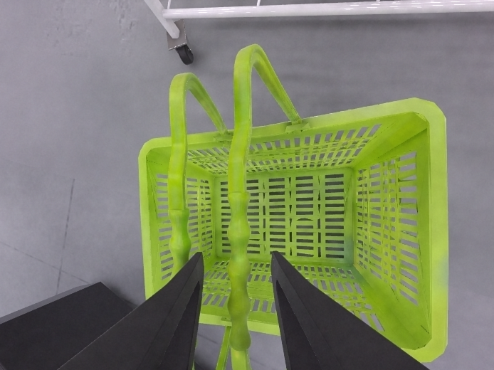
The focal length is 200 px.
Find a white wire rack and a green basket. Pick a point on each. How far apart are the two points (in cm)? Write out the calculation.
White wire rack: pixel (183, 44), depth ≈ 40.0 cm
Green basket: pixel (417, 119), depth ≈ 19.8 cm
Difference across the image ≈ 36.9 cm
Depth difference = 40.0 − 19.8 = 20.2 cm
Total distance = √(difference across the image² + depth difference²) = √(36.9² + 20.2²) = 42.1 cm
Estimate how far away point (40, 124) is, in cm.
60.5
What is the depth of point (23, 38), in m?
0.617
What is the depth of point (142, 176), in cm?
28.6
